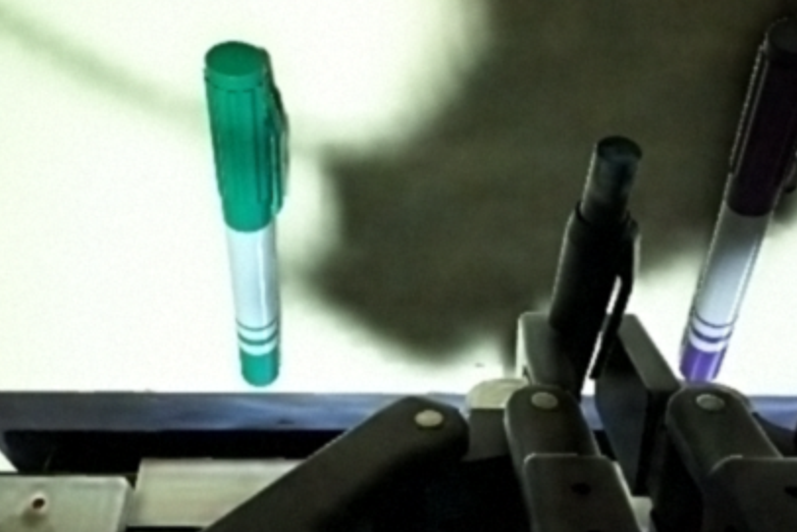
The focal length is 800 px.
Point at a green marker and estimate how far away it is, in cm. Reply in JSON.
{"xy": [230, 89], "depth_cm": 19.4}
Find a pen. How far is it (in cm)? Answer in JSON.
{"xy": [589, 230], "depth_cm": 13.3}
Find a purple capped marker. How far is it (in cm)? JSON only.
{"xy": [784, 77], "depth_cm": 19.1}
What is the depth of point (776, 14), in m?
0.193
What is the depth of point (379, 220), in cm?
25.1
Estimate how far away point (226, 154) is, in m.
0.211
